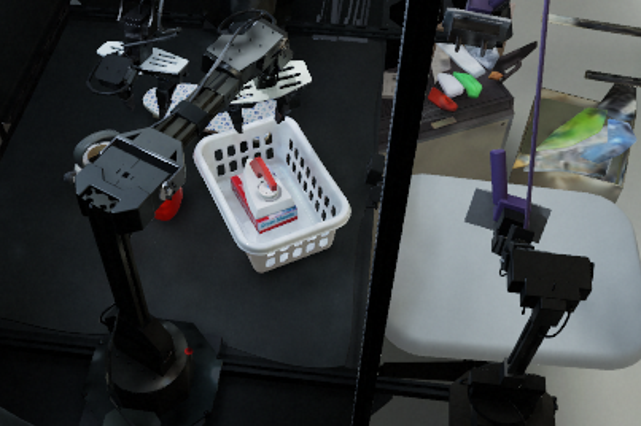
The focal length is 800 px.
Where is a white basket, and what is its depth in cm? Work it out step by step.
Position in the image: (314, 232)
Endpoints: (222, 215), (322, 163)
Span in pixels = sqrt((322 - 222)**2 + (215 - 163)**2) = 113 px
Physical span ~ 20.2 cm
Distance = focal length * physical span / span in pixels = 800 * 20.2 / 113 = 143.0 cm
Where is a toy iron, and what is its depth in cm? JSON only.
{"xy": [269, 197], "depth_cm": 140.9}
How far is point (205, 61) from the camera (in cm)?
106.1
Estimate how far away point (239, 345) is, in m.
1.290
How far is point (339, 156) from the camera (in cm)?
155.9
